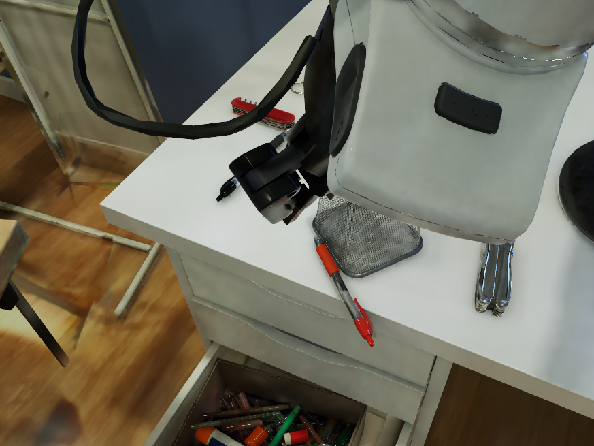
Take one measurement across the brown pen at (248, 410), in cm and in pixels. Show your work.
Physical size: about 12.2 cm
Opposite edges: (203, 415), (288, 406)
Apparent size = sqrt((288 - 203)^2 + (415 - 406)^2) = 85 px
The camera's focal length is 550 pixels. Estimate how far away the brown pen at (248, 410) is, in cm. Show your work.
Depth = focal length * physical size / apparent size = 550 * 12.2 / 85 = 78.9 cm
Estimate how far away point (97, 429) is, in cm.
120.6
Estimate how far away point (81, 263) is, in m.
1.488
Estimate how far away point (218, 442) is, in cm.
76.4
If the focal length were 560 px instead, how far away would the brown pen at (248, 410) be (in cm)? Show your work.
Depth = focal length * physical size / apparent size = 560 * 12.2 / 85 = 80.4 cm
